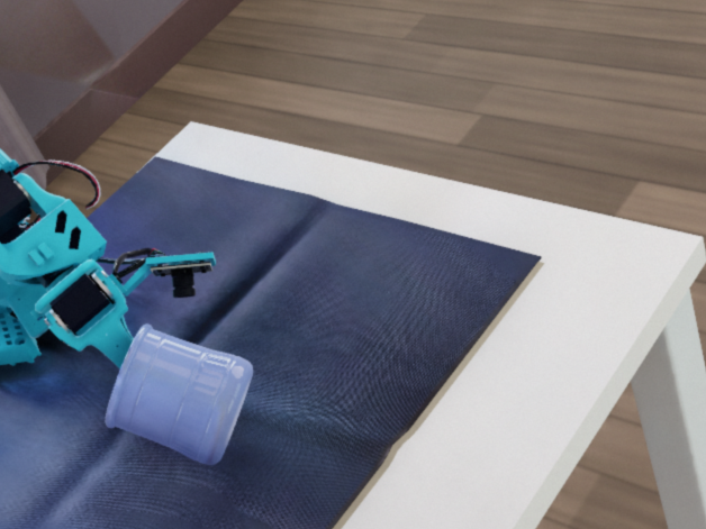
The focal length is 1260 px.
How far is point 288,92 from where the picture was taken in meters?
2.53

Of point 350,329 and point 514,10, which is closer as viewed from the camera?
point 350,329

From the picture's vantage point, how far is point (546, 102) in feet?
7.36

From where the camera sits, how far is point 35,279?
814 mm

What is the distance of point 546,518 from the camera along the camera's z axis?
5.307ft

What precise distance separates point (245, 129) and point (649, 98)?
78.2 centimetres

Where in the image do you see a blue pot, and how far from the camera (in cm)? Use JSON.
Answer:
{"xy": [155, 402], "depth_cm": 75.0}

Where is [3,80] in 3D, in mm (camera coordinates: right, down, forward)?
(-680, -359, 2433)

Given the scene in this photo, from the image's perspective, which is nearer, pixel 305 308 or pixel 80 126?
pixel 305 308

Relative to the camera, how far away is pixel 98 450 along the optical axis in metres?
0.87

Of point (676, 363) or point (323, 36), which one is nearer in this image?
point (676, 363)

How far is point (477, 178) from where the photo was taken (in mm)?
2151

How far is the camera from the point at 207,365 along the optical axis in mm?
761

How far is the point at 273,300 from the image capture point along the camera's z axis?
929 millimetres

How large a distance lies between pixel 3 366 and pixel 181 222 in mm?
183

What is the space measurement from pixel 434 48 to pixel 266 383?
1703 millimetres

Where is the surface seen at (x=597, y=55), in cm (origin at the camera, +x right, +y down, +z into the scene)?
(44.2, -37.9, 229.8)

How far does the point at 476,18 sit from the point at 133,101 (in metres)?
0.75
